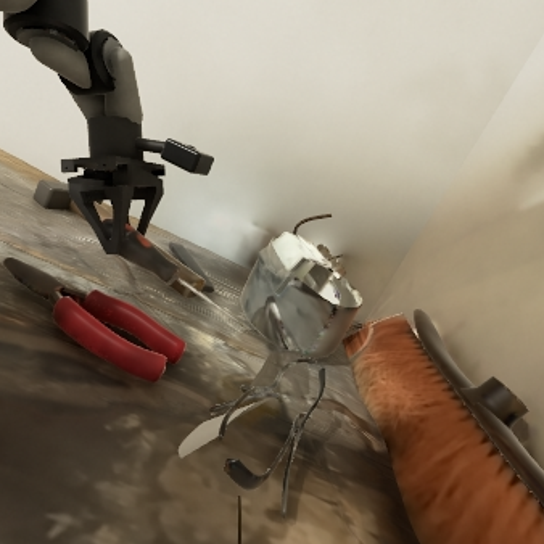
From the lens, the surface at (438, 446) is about 31.1 cm away.
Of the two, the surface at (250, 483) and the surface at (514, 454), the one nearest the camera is the surface at (250, 483).
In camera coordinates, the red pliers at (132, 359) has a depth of 28.8 cm.
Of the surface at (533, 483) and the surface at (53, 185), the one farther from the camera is the surface at (53, 185).
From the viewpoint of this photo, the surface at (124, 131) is 34.6 cm away.
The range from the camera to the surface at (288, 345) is 45.3 cm.
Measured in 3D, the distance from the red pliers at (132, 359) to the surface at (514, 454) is 29.1 cm.
